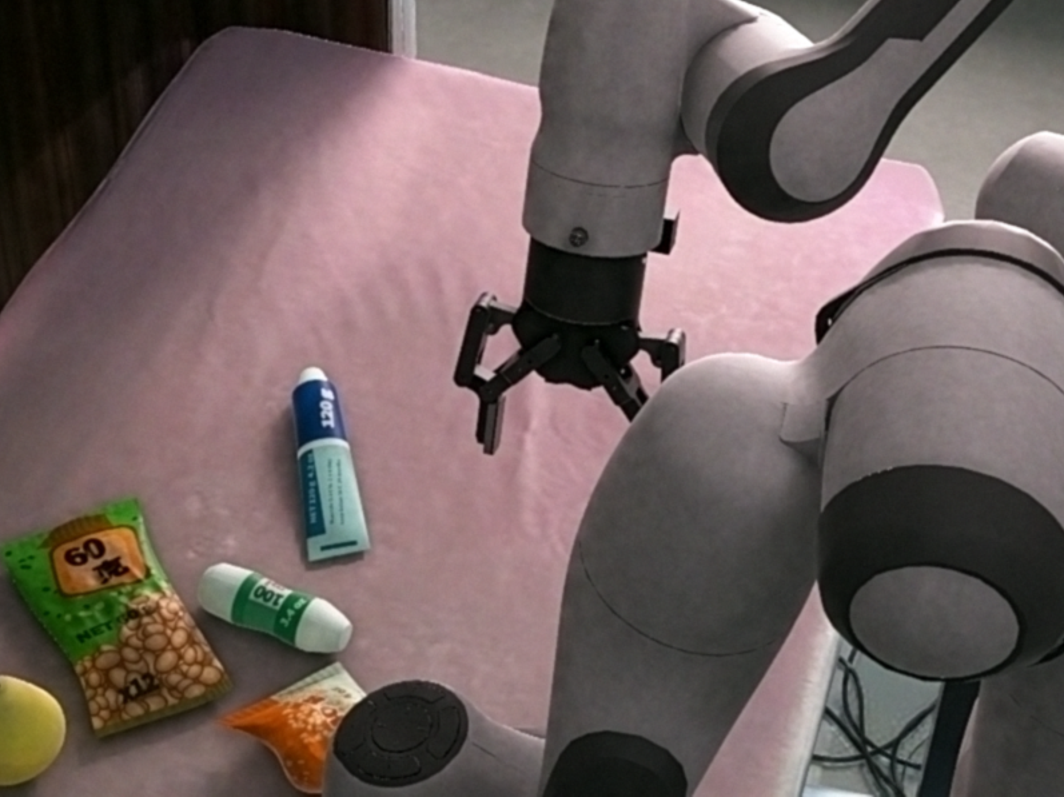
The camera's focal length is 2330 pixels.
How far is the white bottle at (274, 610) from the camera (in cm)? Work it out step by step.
Actual size ≈ 10.7 cm
Opposite edges: (200, 580), (329, 632)
Apparent size = √((329 − 200)² + (632 − 580)²) = 139 px
Distance = focal length × actual size / apparent size = 2330 × 10.7 / 139 = 179.4 cm
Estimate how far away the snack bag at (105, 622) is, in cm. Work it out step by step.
Actual size ≈ 8.8 cm
Opposite edges: (60, 645), (172, 588)
Apparent size = √((172 − 60)² + (645 − 588)²) = 126 px
Distance = focal length × actual size / apparent size = 2330 × 8.8 / 126 = 162.7 cm
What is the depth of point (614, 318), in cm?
145.2
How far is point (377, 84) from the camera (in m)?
2.191
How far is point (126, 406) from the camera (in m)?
1.866
